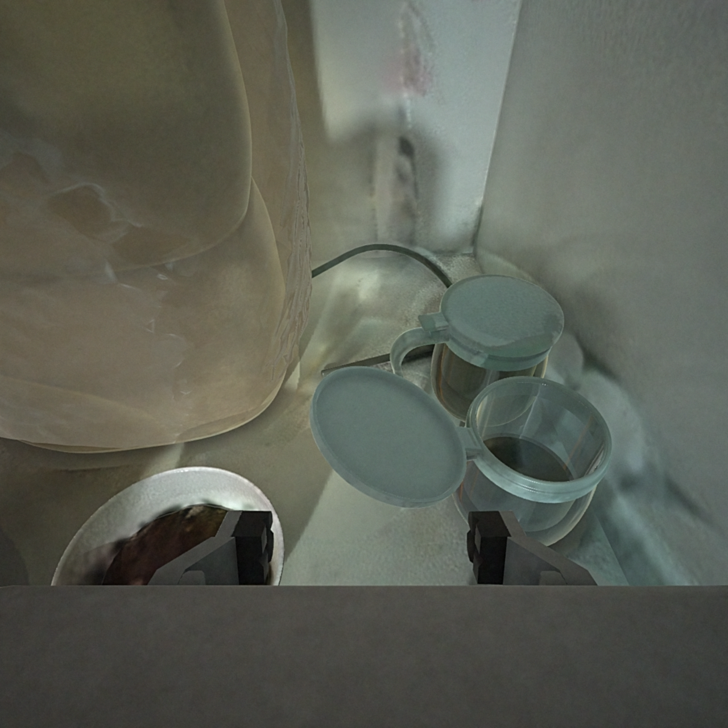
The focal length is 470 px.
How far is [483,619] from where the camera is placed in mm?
103

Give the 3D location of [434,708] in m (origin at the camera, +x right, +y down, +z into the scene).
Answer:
(0.013, 0.062, 0.085)

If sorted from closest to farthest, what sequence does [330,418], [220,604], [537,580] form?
[220,604] < [537,580] < [330,418]

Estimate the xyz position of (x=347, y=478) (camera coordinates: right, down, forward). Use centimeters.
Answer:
(-0.7, 5.0, 20.7)

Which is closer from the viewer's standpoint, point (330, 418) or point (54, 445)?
point (330, 418)

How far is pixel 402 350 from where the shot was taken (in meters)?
0.332

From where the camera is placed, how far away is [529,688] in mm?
88

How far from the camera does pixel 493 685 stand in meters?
0.089

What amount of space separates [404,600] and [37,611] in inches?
3.25

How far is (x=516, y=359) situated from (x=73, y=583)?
28.8 cm

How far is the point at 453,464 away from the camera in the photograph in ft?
0.805

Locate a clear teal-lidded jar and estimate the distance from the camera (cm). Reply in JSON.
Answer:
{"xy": [532, 427], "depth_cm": 32.5}

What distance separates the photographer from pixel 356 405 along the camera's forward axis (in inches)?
9.77

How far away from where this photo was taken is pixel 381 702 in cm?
8.6

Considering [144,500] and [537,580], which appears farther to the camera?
[144,500]

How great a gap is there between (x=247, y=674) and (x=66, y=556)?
8.20 inches

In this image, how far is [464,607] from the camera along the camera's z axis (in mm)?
106

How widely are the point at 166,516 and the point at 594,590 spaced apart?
0.252 meters

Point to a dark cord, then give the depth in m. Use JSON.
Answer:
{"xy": [422, 261], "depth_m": 0.500}
